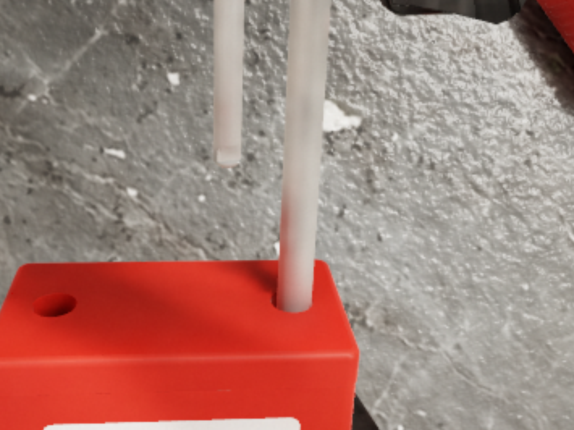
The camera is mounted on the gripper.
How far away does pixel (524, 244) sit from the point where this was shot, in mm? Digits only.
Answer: 216
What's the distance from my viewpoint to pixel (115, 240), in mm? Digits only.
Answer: 201
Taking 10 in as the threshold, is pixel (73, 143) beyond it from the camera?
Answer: No
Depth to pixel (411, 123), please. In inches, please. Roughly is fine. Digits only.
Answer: 8
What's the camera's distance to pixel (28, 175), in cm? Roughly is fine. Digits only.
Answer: 20
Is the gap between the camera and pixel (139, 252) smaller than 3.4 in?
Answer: No
